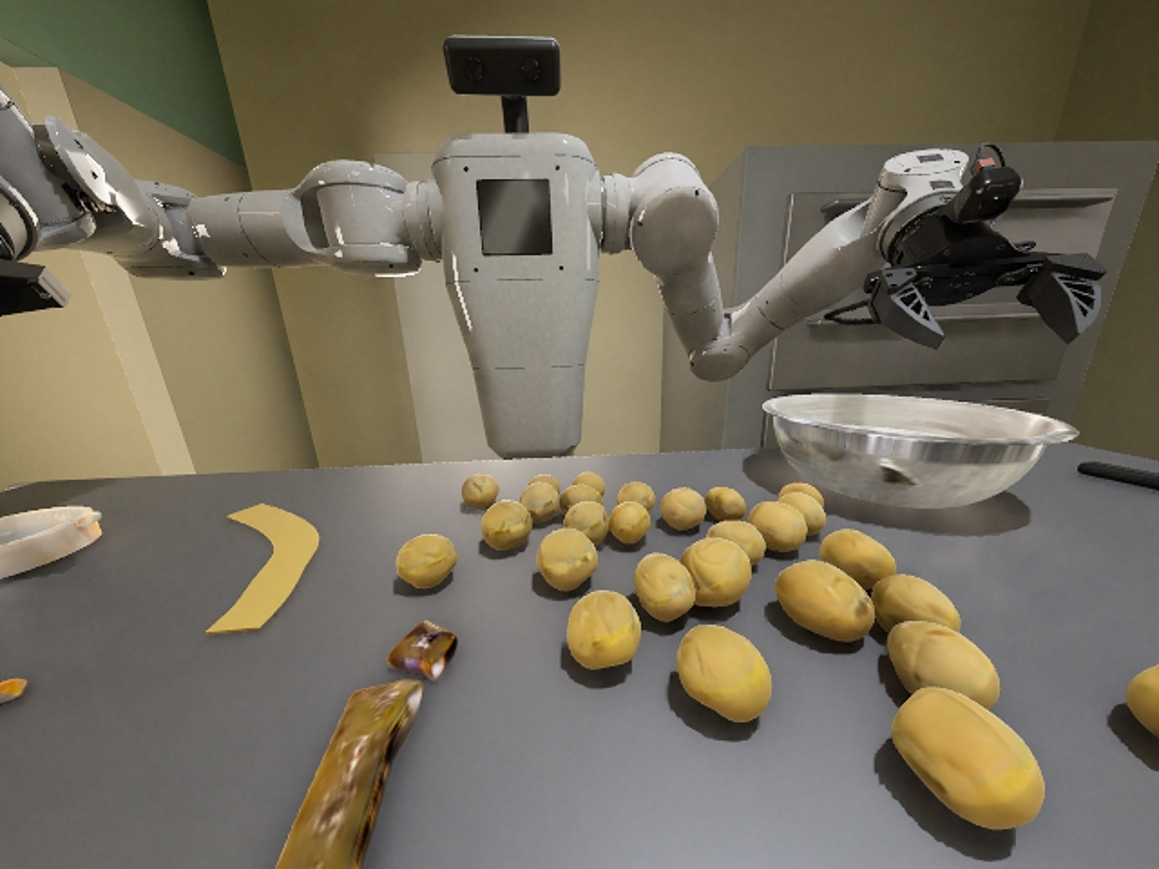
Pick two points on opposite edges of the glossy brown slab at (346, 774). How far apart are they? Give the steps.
Actual size ≈ 2.4 cm
Edges: (320, 763), (385, 790)
Apparent size = √((385 − 320)² + (790 − 763)²) = 70 px
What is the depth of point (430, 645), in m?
0.16
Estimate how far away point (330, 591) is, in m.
0.22
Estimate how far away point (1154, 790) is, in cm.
11.3
